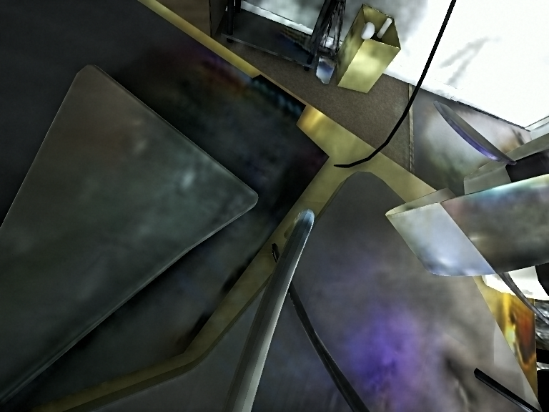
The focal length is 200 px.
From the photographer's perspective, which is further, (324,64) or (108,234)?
(324,64)

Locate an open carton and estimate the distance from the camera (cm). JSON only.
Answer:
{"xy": [352, 56], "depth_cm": 122.9}

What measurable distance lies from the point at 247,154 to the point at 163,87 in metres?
0.093

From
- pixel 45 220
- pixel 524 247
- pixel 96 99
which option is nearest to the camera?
pixel 524 247

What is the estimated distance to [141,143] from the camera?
137 millimetres

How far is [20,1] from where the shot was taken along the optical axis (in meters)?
0.167

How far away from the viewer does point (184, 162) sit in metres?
0.141

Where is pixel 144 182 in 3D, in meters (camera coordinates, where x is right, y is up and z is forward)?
(-0.084, 0.015, 0.130)

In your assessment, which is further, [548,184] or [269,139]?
[269,139]

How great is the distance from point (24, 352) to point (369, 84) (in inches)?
68.22

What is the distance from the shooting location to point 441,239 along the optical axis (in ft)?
0.315

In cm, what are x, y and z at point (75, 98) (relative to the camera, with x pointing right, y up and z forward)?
(-13.4, 7.3, 13.6)

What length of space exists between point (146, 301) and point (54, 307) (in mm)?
40

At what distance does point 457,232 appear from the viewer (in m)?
0.090

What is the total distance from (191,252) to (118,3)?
24.7 centimetres

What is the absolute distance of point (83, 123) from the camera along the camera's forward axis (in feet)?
0.433

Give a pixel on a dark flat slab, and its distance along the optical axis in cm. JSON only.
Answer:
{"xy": [131, 224], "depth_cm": 12.0}

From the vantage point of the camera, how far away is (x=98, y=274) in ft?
0.358

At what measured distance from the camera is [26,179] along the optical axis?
114 mm
